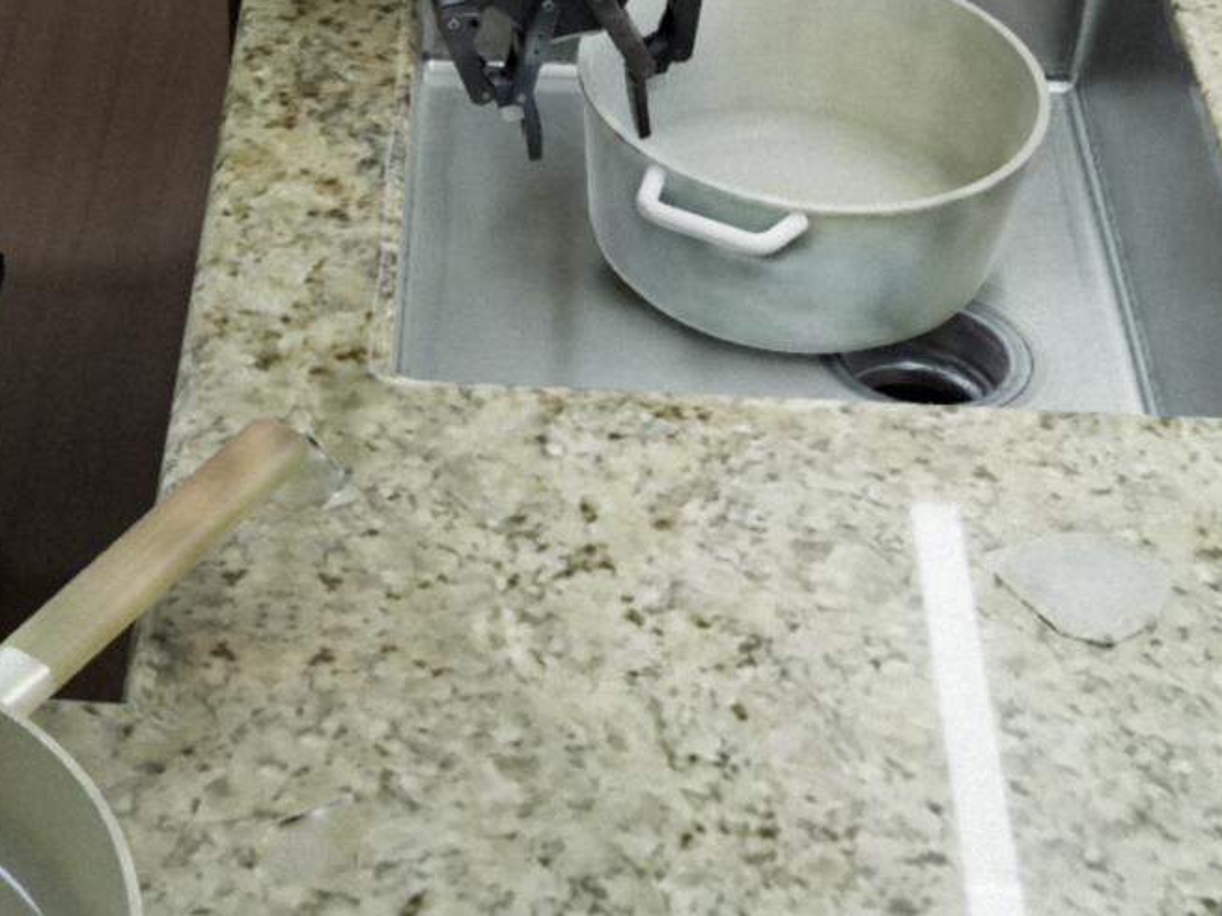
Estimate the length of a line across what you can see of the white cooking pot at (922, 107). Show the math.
True size ≈ 23.7 cm
Edge pixels: (588, 170), (1046, 132)
Apparent size = √((1046 − 588)² + (170 − 132)²) = 460 px
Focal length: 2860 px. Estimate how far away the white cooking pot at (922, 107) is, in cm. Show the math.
Distance from the camera = focal length × true size ÷ apparent size = 2860 × 23.7 ÷ 460 = 147.4 cm
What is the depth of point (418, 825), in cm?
101.0
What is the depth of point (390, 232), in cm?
130.0
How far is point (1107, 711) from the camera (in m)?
1.061
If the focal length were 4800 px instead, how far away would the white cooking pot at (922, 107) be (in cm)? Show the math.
Distance from the camera = focal length × true size ÷ apparent size = 4800 × 23.7 ÷ 460 = 247.3 cm
